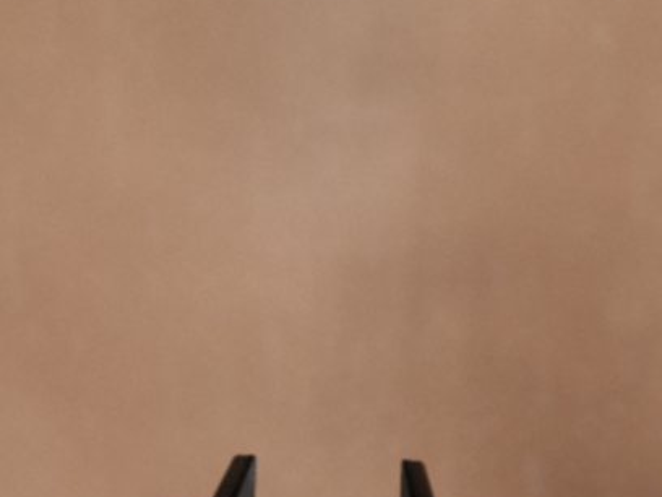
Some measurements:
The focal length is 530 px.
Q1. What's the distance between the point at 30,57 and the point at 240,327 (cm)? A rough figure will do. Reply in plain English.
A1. The distance from the point at 30,57 to the point at 240,327 is 20 cm.

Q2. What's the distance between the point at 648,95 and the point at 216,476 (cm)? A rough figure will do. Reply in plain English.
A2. The distance from the point at 648,95 to the point at 216,476 is 34 cm.

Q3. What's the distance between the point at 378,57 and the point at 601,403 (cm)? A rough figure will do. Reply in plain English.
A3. The distance from the point at 378,57 to the point at 601,403 is 23 cm.

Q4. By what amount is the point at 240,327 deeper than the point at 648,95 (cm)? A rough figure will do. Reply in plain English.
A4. In this image, the point at 240,327 is behind the point at 648,95 by roughly 7 cm.

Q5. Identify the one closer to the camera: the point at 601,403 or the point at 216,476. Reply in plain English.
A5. Looking at the point at 601,403 and the point at 216,476, what sits nearer the lens is the point at 601,403.

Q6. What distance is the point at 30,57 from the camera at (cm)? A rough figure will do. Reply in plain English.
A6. In this image, the depth of the point at 30,57 is roughly 29 cm.

